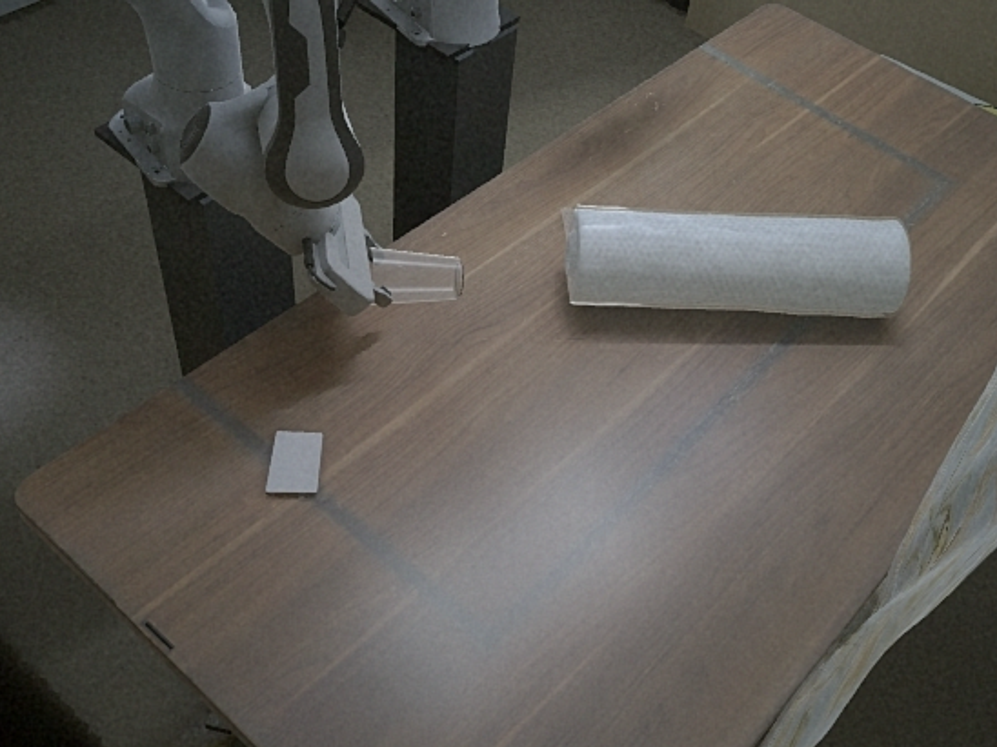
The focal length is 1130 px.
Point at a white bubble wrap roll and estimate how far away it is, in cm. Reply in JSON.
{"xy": [881, 249], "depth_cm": 139.0}
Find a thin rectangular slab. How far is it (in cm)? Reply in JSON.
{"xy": [290, 466], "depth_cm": 122.6}
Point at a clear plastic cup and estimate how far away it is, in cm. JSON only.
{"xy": [404, 280], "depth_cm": 135.2}
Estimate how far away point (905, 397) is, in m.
1.387
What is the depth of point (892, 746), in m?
2.029
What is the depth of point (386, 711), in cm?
106.4
